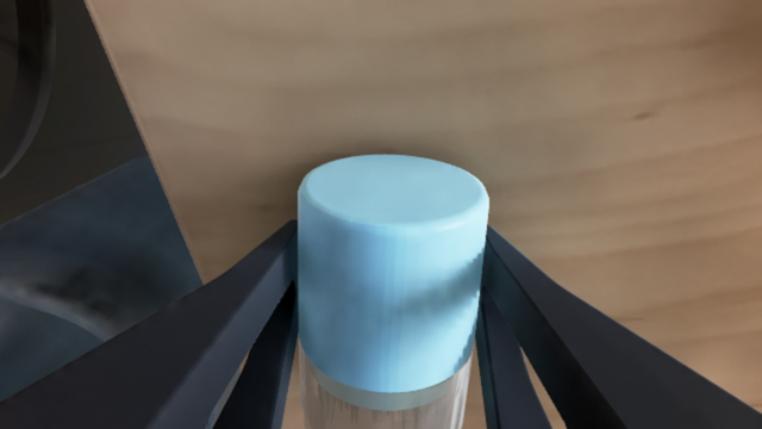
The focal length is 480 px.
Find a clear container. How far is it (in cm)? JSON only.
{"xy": [407, 317], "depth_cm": 9.1}
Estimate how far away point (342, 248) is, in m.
0.087
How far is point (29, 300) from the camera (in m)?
0.282
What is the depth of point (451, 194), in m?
0.096
